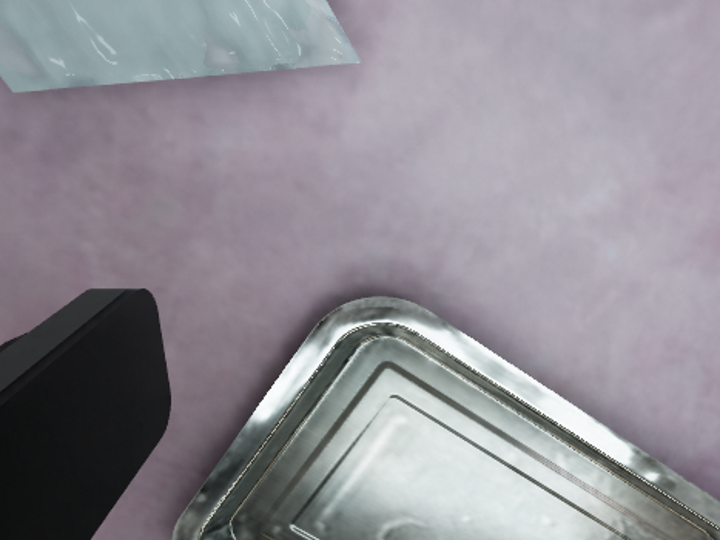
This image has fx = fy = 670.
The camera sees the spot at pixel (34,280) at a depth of 31.9 cm.
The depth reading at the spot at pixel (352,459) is 32.8 cm.
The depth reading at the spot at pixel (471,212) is 28.4 cm.
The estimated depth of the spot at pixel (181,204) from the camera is 29.8 cm.
